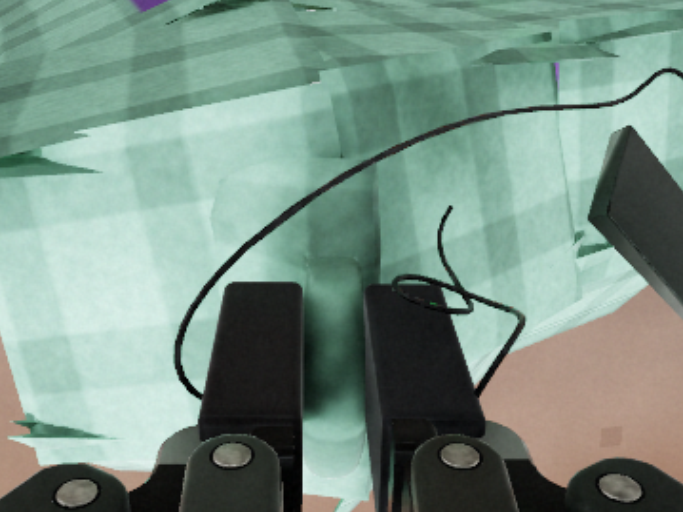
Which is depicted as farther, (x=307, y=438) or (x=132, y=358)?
(x=132, y=358)

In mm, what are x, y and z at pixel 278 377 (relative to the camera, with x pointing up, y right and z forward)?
(-18, -9, 127)

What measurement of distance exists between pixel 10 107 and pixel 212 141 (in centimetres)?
6.2

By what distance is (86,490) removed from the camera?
0.330ft

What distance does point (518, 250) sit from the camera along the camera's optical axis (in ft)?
0.76

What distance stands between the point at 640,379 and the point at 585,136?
0.76 m

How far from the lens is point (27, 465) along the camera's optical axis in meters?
0.93

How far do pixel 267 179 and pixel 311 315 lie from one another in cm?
3.3

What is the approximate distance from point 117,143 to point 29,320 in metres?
0.05

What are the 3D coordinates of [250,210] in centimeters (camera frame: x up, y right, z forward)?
(0.9, -1.9, 17.3)

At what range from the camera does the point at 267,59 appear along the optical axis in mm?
198

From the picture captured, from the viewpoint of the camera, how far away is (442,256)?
17.1 cm

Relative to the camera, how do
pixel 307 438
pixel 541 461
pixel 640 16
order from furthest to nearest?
pixel 541 461
pixel 640 16
pixel 307 438

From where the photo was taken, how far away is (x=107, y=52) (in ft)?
0.75

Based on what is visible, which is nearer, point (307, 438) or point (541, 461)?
point (307, 438)

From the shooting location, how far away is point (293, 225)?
167mm

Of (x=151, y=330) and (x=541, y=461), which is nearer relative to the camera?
(x=151, y=330)

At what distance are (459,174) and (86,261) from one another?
0.09 metres

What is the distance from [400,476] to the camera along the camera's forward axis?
0.384 feet

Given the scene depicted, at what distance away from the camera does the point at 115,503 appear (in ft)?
0.33

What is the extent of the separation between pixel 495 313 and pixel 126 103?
10.7 cm

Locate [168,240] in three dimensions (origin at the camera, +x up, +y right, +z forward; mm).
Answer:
(3, -38, 183)

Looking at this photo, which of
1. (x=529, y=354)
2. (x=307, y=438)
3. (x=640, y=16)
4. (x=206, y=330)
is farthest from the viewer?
(x=529, y=354)
